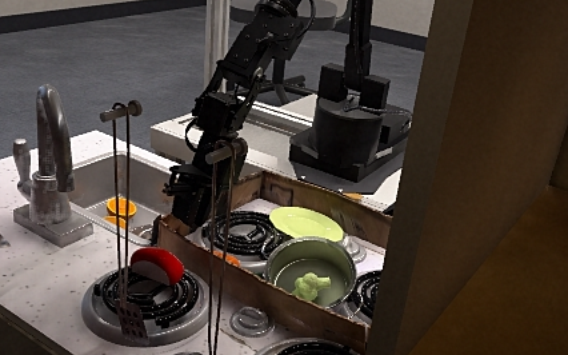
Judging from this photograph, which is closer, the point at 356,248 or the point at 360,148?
the point at 356,248

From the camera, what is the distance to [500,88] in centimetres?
34.3

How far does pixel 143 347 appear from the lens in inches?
22.16

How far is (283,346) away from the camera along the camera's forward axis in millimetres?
571

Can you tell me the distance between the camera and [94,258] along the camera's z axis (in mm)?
687

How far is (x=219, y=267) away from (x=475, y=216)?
31.8 cm

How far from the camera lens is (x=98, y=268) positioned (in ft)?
2.196

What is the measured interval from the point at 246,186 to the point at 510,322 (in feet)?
1.544

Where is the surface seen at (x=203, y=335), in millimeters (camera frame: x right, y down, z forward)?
(-77, 151, 586)

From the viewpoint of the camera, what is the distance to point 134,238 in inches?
28.62

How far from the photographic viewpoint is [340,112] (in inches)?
33.50

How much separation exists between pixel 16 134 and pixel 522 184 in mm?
2265

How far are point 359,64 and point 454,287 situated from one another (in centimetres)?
48.3

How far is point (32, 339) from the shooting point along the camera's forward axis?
57.6cm

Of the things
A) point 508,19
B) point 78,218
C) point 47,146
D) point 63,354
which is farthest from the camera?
point 78,218

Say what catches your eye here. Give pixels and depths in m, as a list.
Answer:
- tap spout (54, 143): 0.604 m
- light green broccoli (304, 283): 0.619 m

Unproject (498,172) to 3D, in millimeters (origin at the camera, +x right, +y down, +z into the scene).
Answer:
(140, -3, 408)

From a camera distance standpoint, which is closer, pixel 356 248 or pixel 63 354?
pixel 63 354
